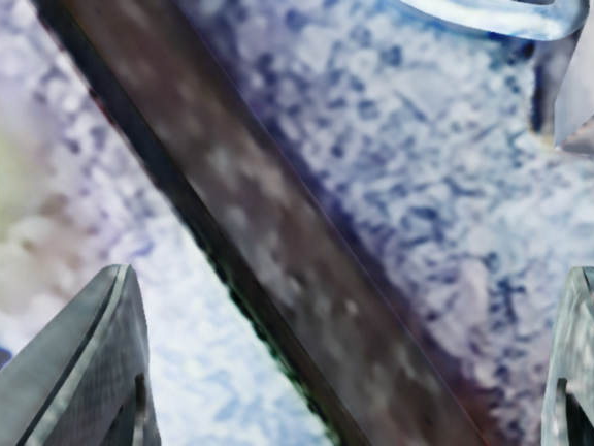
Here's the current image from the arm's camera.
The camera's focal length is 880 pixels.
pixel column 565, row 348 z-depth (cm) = 9.2
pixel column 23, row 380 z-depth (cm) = 7.6
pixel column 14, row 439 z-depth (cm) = 6.8
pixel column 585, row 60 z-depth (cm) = 31.5
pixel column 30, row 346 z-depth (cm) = 8.2
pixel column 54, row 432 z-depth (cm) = 6.9
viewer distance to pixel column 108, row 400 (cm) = 8.4
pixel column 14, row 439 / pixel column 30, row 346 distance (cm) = 1.5
